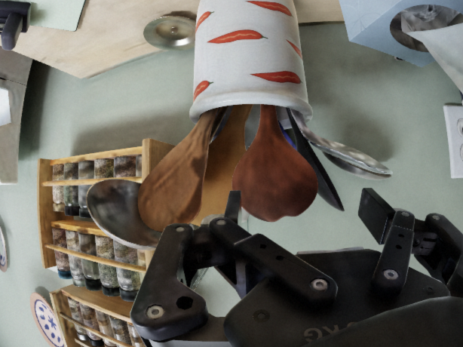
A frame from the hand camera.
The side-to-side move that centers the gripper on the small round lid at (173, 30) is 15 cm left.
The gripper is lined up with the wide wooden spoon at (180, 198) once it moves 10 cm left and 2 cm down.
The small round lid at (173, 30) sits 33 cm from the camera.
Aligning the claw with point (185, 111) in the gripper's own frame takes 14 cm left and 3 cm up.
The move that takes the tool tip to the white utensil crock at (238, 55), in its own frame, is 5 cm left, 10 cm up and 10 cm forward.
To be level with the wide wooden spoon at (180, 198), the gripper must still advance 4 cm.
